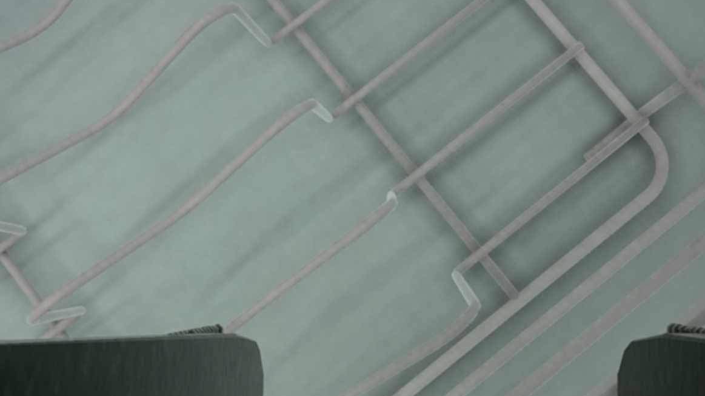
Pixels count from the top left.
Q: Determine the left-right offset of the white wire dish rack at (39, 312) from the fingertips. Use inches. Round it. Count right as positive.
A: -3
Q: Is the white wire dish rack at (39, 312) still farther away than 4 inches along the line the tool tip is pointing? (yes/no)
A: No
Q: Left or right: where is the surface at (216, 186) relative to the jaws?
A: left
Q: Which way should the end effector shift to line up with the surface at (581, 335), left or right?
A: right
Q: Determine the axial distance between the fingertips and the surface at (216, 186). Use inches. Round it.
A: 3
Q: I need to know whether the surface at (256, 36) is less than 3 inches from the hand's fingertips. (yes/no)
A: No
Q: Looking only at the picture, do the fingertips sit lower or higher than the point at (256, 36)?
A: Lower
